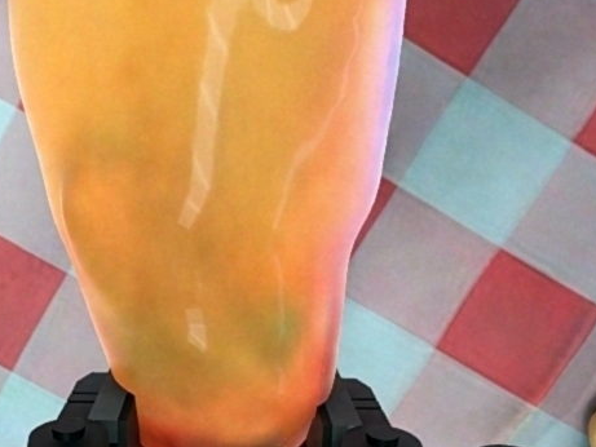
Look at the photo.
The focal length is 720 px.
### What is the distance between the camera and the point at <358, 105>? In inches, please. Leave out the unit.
4.3

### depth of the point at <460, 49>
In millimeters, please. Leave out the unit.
237

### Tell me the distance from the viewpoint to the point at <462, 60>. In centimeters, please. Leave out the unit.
23.8

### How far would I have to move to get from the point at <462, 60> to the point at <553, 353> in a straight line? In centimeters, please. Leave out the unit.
10.3

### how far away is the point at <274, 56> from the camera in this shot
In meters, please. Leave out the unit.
0.103

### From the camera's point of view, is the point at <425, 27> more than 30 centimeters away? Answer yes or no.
no

